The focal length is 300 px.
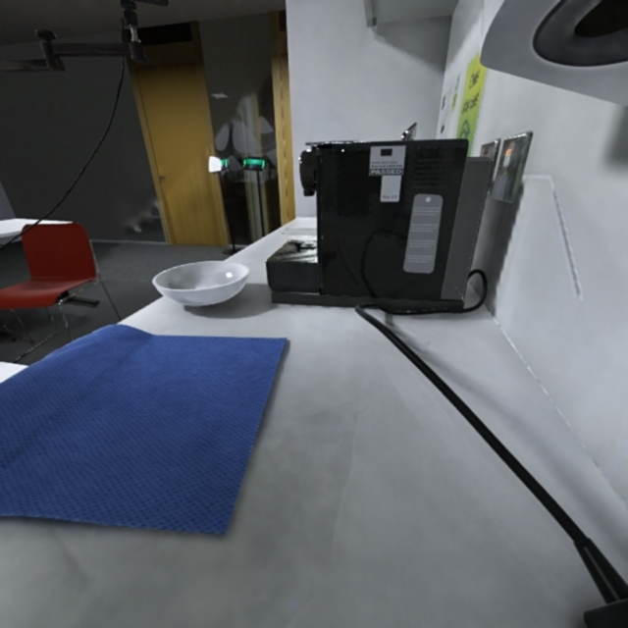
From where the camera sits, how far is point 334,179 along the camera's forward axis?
16.44 inches

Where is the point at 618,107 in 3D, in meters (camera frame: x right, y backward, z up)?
(0.247, -0.243, 0.167)

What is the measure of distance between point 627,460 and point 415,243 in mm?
313

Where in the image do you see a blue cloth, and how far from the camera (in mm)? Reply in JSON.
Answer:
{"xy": [142, 408], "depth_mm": 298}

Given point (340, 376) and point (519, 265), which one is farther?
point (519, 265)

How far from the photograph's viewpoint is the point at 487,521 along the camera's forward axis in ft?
0.657

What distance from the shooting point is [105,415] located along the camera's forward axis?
0.289m

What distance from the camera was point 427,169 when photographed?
1.289 ft

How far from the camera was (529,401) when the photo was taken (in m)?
0.299

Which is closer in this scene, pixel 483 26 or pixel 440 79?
pixel 483 26

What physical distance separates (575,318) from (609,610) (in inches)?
8.53

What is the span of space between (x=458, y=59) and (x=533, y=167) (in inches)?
29.54

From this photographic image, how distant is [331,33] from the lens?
110.4cm

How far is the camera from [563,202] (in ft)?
1.007

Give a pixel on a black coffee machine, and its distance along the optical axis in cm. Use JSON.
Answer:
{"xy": [396, 209], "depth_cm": 42.1}

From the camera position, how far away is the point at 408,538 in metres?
0.192

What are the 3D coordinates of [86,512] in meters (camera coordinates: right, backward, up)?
(-0.156, -0.206, -0.137)

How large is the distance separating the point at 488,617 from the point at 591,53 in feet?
1.056

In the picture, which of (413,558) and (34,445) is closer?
(413,558)
